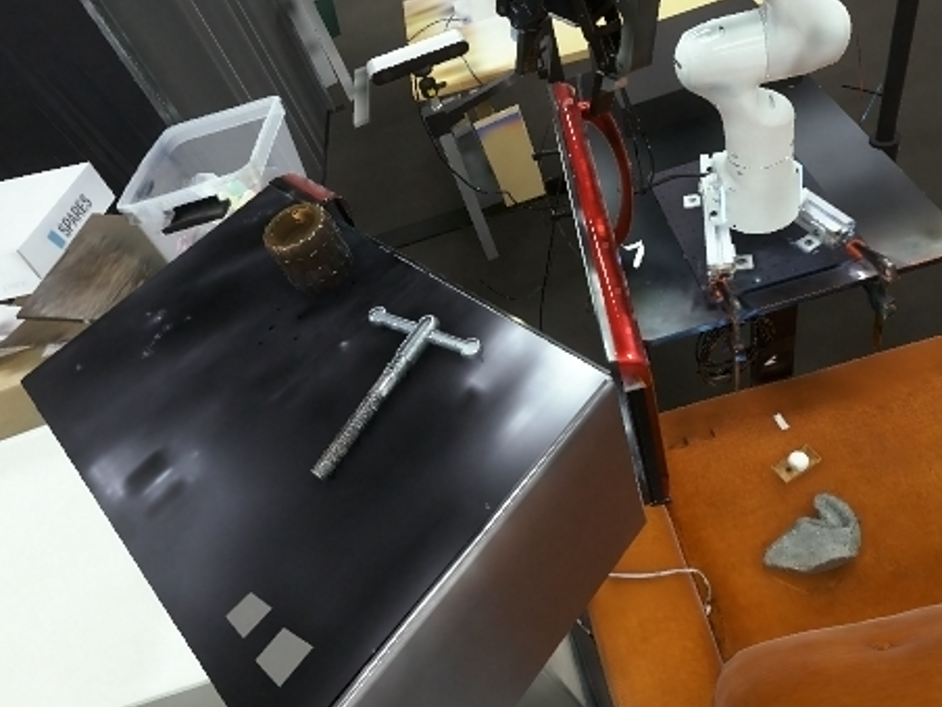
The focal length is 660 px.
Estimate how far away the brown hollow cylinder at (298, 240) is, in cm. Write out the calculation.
Actual size ≈ 5.9 cm
Edges: (273, 258), (331, 219)
Apparent size = √((331 − 273)² + (258 − 219)²) = 70 px
Distance from the camera = focal length × actual size ÷ apparent size = 660 × 5.9 ÷ 70 = 55.6 cm
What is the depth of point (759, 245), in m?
1.280
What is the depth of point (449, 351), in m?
0.519
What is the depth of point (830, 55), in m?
0.991
